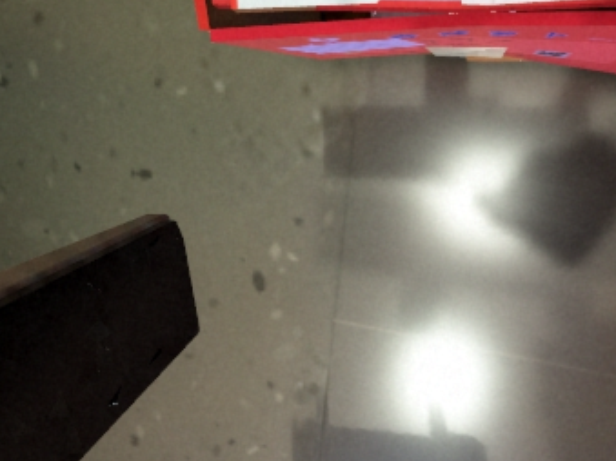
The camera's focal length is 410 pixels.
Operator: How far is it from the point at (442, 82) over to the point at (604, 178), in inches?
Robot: 5.3
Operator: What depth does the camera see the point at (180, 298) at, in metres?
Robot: 0.084
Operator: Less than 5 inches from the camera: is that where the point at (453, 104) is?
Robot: No.
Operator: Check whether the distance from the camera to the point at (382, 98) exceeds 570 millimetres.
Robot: No.
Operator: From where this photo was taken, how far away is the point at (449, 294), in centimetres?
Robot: 31.0
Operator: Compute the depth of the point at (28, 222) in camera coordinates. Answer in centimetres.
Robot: 44.7
